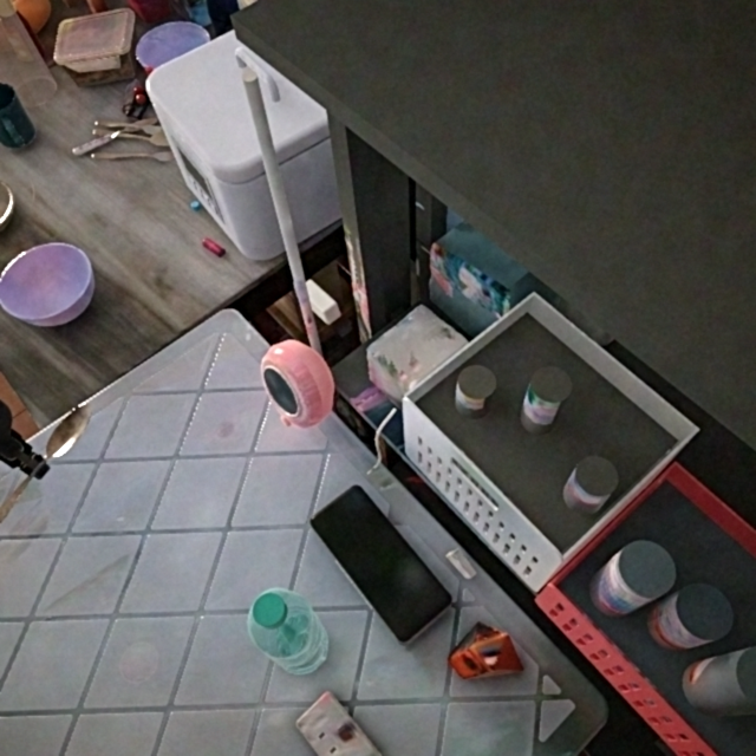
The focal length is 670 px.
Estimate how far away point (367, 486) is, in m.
0.95
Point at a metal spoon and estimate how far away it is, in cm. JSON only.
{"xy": [72, 428], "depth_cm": 91.5}
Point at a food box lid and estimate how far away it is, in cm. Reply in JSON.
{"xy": [104, 43], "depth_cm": 133.7}
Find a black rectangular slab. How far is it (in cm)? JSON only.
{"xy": [364, 525], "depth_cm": 87.3}
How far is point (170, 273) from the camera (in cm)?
115.1
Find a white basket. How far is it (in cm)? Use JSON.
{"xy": [533, 427], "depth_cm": 70.9}
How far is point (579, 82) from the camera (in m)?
0.42
